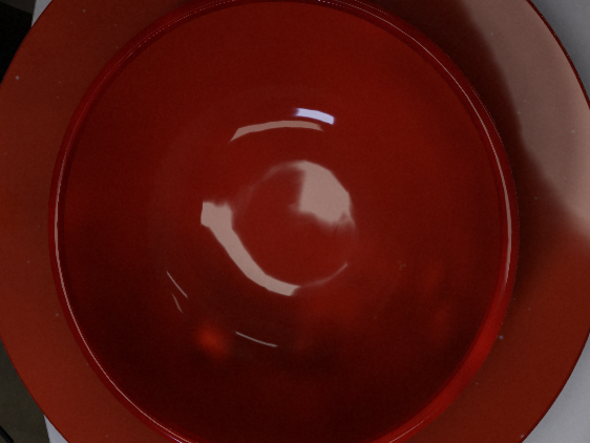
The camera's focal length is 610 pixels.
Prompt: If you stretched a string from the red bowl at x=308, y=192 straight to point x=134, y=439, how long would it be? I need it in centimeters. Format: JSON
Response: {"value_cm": 12.8}

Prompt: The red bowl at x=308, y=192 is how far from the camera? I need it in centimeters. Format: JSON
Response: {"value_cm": 25.0}

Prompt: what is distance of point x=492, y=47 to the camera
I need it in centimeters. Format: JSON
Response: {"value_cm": 21.6}

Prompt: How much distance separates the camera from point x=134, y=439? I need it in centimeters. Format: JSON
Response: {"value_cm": 26.3}

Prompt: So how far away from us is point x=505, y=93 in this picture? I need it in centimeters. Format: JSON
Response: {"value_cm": 21.7}

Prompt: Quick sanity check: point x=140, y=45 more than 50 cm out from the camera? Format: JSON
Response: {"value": false}

